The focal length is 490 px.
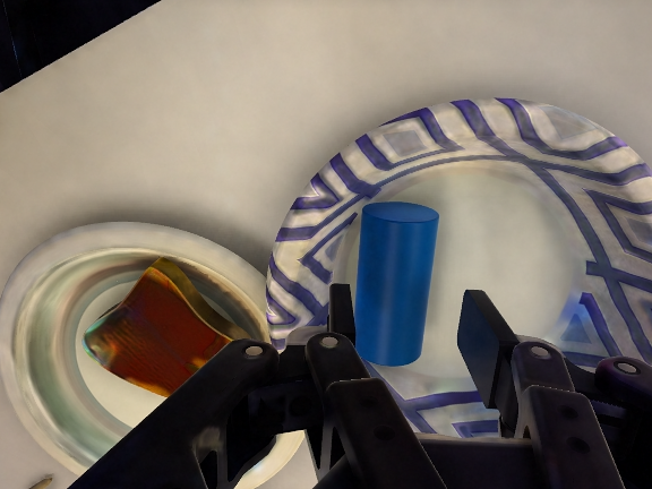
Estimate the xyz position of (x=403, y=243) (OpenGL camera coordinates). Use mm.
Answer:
(28, 0, -175)

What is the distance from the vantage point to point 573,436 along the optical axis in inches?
3.42

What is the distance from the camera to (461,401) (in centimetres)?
21.6

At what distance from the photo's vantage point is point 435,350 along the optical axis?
22.1cm

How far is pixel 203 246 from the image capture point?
201mm

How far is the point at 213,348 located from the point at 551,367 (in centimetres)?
14.1

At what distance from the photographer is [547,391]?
0.326 ft

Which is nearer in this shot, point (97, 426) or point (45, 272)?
point (45, 272)

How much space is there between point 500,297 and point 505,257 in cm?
1.8

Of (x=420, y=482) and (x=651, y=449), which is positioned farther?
(x=651, y=449)

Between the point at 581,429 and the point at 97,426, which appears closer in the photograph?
the point at 581,429

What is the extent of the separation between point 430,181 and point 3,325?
0.657ft

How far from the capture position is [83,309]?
0.758 feet

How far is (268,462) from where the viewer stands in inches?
9.13

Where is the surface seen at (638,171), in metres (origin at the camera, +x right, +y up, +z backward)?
(0.098, 0.023, -0.154)

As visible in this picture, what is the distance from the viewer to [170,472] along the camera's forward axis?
3.13 inches

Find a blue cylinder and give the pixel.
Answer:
(399, 256)

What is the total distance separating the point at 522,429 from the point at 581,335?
0.12m
